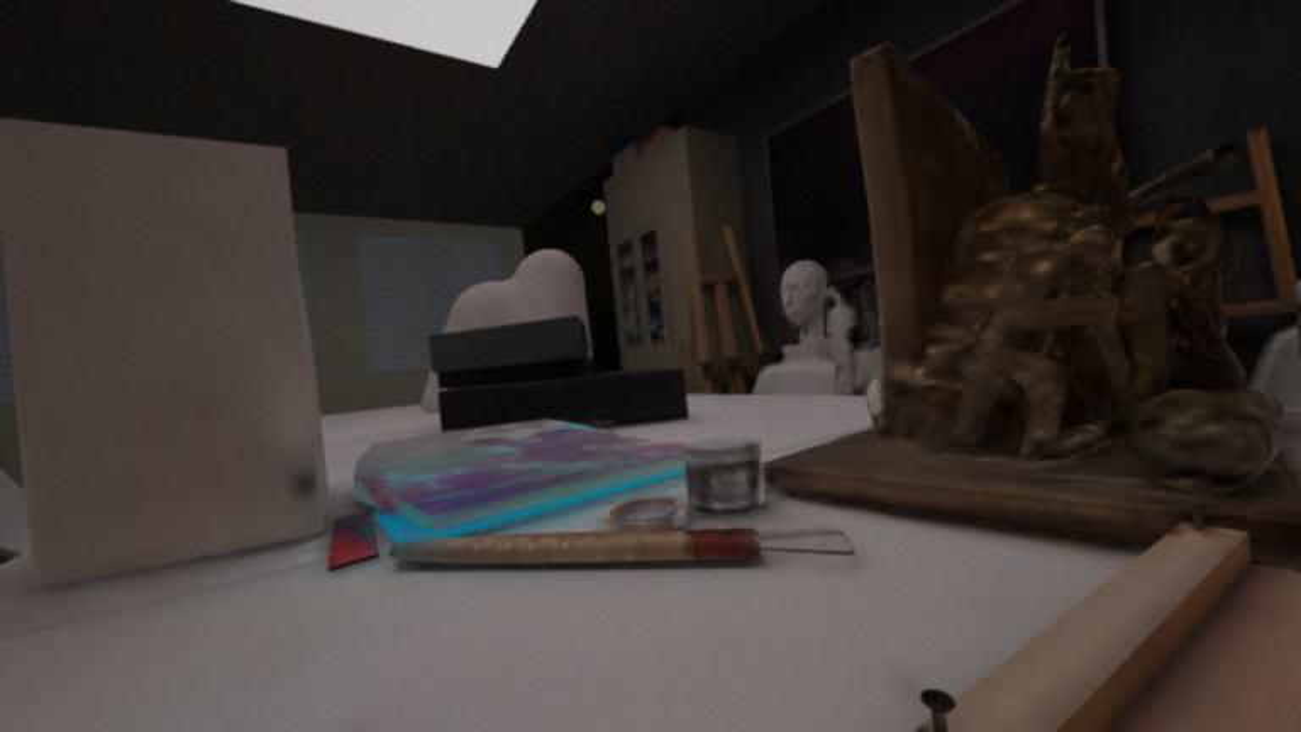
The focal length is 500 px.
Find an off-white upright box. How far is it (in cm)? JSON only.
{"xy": [146, 461], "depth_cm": 36.6}
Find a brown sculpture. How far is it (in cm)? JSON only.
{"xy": [1054, 400], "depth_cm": 30.9}
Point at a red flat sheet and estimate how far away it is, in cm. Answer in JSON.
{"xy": [361, 537], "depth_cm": 38.1}
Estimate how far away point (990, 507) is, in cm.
30.0
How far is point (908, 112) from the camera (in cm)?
47.2
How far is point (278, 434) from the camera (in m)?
0.400
